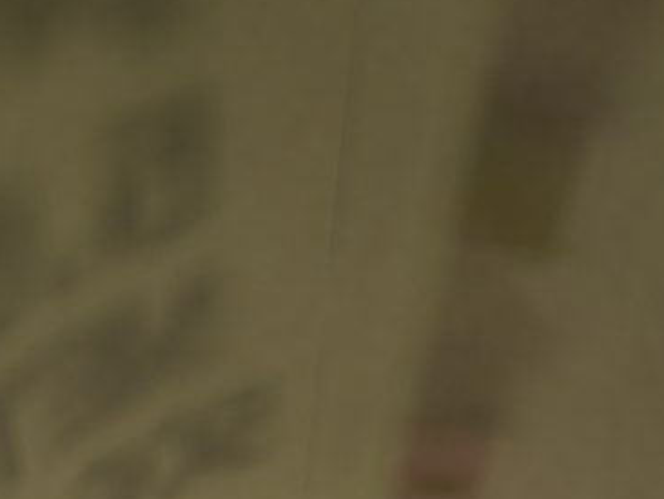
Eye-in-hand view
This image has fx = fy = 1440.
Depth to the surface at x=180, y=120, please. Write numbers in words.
Seven centimetres
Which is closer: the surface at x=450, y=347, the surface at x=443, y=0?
The surface at x=443, y=0
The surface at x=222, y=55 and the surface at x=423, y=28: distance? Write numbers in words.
One centimetre
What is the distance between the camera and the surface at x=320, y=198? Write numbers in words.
Eight centimetres
